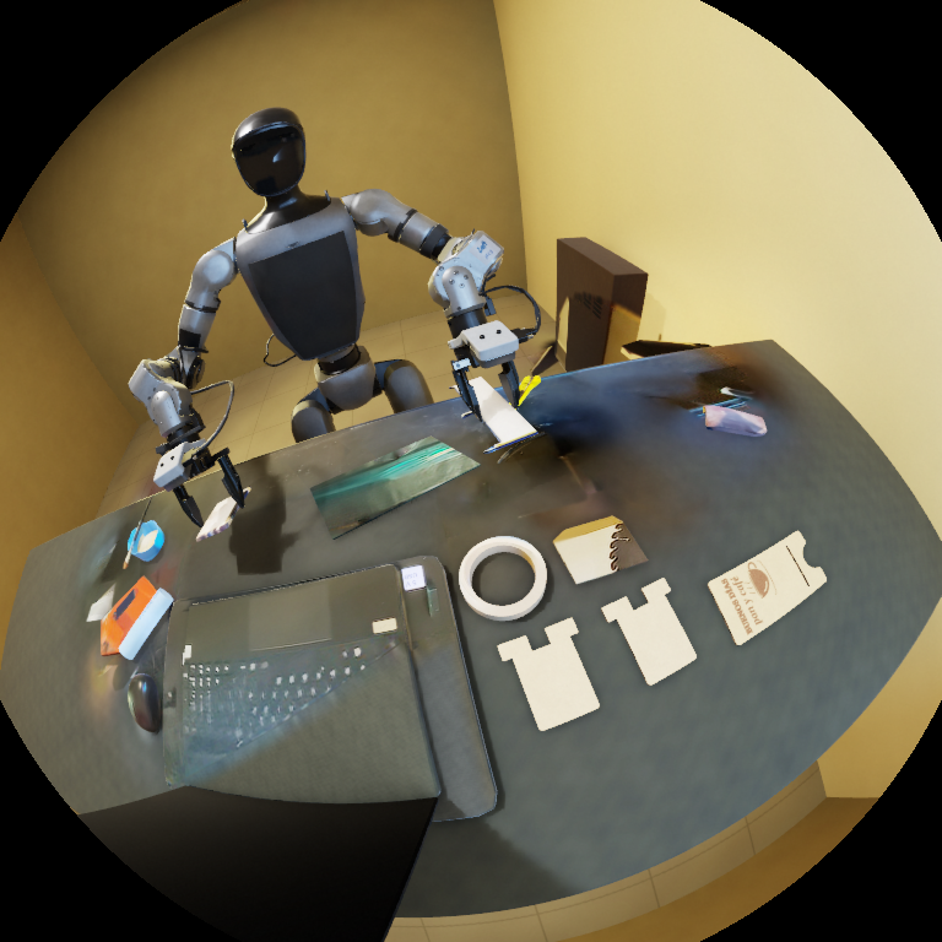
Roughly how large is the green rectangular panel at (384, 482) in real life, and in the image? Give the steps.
True span: about 21.7 cm
Endpoints: (321, 514), (452, 448)
Span in pixels = sqrt((452 - 321)^2 + (514 - 448)^2) = 147 px
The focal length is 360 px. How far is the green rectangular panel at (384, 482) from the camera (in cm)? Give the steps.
Distance from the camera = focal length * true span / span in pixels = 360 * 21.7 / 147 = 53.1 cm
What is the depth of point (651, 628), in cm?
33.1
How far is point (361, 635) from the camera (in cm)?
34.6
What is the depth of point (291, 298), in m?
0.503
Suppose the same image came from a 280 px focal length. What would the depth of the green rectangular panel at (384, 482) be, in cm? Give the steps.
Distance from the camera = focal length * true span / span in pixels = 280 * 21.7 / 147 = 41.3 cm
